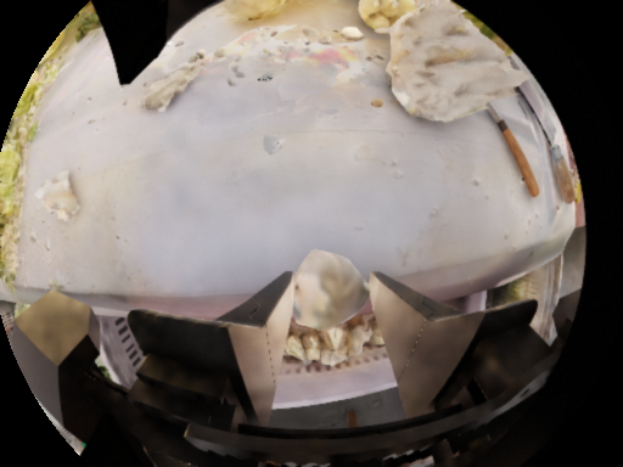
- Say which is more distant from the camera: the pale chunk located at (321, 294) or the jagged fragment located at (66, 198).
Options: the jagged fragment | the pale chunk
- the jagged fragment
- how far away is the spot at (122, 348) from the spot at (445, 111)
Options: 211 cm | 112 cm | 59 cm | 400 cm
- 59 cm
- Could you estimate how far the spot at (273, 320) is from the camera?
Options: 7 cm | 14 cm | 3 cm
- 7 cm
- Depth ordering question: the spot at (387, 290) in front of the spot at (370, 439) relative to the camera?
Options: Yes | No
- No
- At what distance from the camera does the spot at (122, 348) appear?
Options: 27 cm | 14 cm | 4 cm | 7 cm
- 27 cm
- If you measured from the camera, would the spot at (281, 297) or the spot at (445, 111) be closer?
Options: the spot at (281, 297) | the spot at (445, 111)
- the spot at (281, 297)
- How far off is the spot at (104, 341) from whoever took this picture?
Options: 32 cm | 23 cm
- 23 cm
